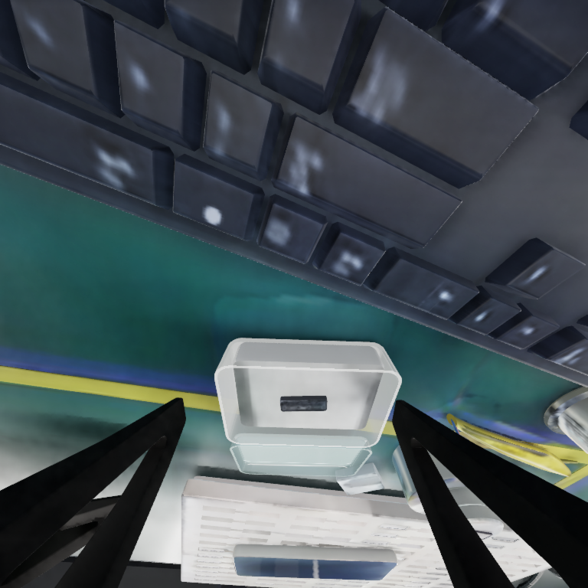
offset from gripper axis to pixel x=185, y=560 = 0.115 metres left, 0.259 metres down.
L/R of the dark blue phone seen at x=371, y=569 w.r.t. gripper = Right.
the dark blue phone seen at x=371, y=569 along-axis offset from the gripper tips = 0.040 metres.
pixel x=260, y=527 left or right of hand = Left.
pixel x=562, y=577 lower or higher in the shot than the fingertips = Lower.
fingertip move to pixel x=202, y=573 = 0.107 metres left, 0.309 metres down, 0.064 metres forward.
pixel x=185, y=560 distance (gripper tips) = 0.289 metres.
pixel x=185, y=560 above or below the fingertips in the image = Below.
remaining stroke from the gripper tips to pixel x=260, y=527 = 0.037 metres.
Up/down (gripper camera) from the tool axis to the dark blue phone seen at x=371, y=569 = Down.
